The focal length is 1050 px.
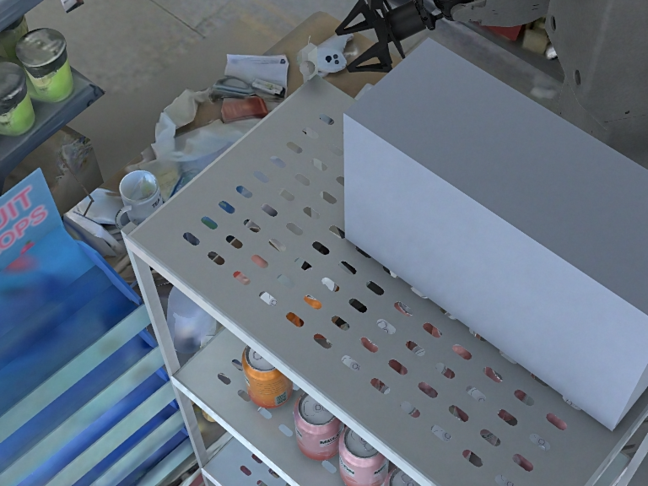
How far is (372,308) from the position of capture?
3.727 feet

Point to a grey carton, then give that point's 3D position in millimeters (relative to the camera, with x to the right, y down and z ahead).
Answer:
(430, 189), at (100, -50, 987)

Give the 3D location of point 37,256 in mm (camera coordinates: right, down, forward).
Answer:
(-400, 18, 1469)

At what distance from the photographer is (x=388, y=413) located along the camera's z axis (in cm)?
106.8

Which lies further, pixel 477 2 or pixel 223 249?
pixel 477 2

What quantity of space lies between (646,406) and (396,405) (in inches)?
9.96

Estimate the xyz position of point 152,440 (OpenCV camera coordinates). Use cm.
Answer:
(-28.0, 32.2, 171.3)

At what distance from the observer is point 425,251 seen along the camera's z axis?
42.29 inches

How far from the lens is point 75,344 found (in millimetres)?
1447

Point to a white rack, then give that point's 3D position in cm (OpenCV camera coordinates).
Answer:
[271,328], at (-5.6, 9.2, 112.5)

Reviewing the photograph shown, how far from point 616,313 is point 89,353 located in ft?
2.53

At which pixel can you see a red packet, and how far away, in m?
(234, 110), 2.235 m

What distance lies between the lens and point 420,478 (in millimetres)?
1040

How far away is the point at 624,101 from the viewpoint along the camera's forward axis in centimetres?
165.7

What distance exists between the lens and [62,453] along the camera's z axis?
63.28 inches

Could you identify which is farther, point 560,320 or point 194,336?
point 194,336

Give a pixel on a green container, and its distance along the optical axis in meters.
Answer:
(43, 60), 2.048 meters

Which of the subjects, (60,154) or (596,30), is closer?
(596,30)

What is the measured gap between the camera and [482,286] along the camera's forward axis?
1.04m

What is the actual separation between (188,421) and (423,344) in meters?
0.64

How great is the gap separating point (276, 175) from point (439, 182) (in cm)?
31.5
